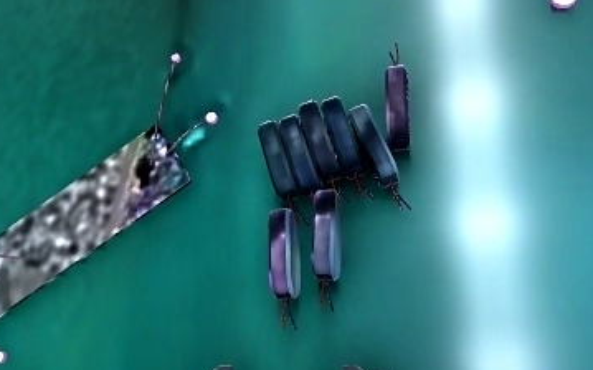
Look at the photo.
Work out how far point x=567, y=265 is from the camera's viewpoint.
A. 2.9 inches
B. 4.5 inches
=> B
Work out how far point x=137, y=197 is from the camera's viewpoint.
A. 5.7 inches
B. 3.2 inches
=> A
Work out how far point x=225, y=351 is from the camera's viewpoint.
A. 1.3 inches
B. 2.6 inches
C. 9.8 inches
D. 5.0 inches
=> D
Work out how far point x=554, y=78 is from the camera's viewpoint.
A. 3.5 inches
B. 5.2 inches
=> B
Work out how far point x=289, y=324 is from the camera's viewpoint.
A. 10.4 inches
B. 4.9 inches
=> B
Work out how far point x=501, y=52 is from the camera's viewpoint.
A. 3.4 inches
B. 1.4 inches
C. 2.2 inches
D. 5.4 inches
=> D
